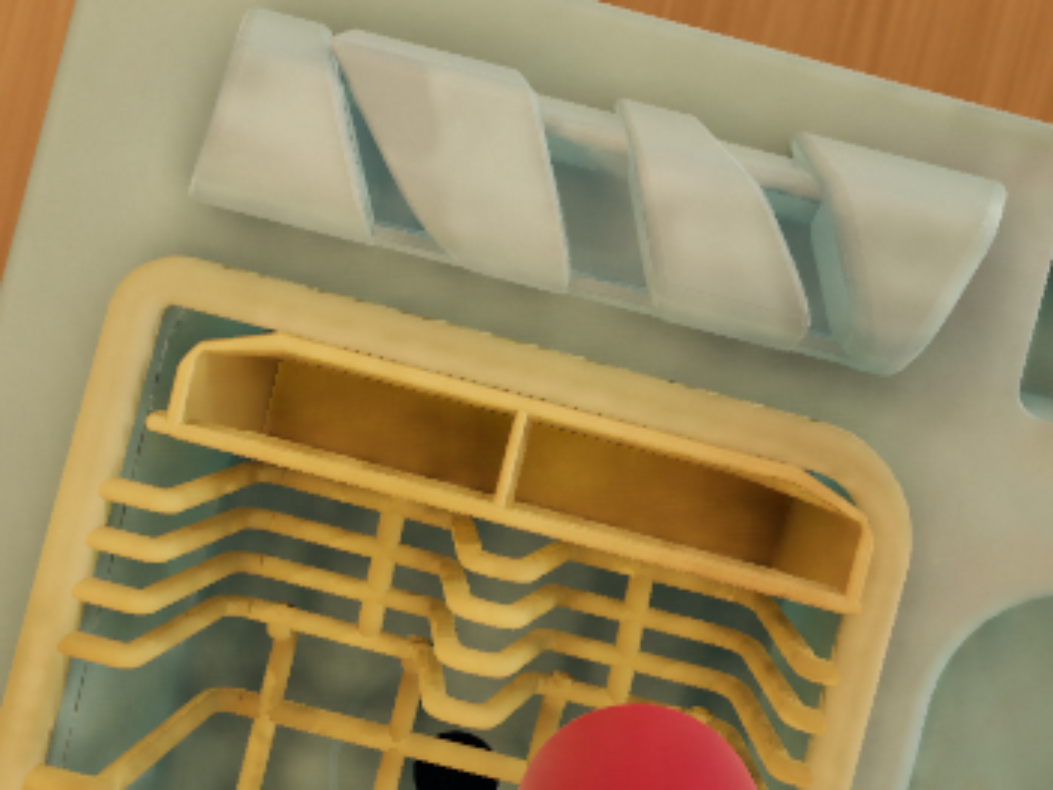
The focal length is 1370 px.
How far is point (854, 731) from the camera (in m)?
0.214
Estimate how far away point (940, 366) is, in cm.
21.9
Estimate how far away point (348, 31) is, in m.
0.213
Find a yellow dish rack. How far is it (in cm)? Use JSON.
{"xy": [462, 441], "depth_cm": 25.3}
